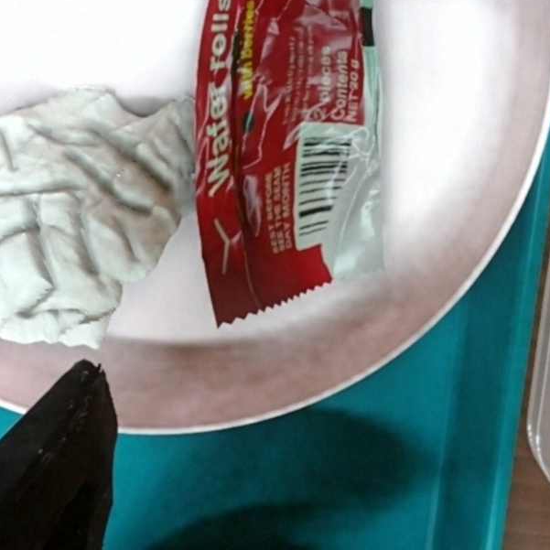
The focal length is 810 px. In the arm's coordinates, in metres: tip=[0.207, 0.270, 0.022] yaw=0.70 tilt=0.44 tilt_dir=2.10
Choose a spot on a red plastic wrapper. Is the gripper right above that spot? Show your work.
Red plastic wrapper: at (250, 139)
Where the gripper would land: (323, 229)
Error right in the picture ≈ -0.018 m
Error up in the picture ≈ 0.023 m
Picture right, in the arm's axes = (cos(yaw), sin(yaw)) = (cos(0.70), sin(0.70)) = (0.765, 0.644)
Picture up, in the arm's axes = (-sin(yaw), cos(yaw)) = (-0.644, 0.765)
Move = error right × picture right + error up × picture up = -0.018 × (0.765, 0.644) + 0.023 × (-0.644, 0.765) = (-0.029, 0.006) m
Goal = tip + move = (0.207, 0.270) + (-0.029, 0.006) = (0.178, 0.276) m
Distance to move = √((-0.029)² + 0.006²) = 0.030 m
Lined up (within 0.02 m)? 0.030 ≥ 0.02, so no
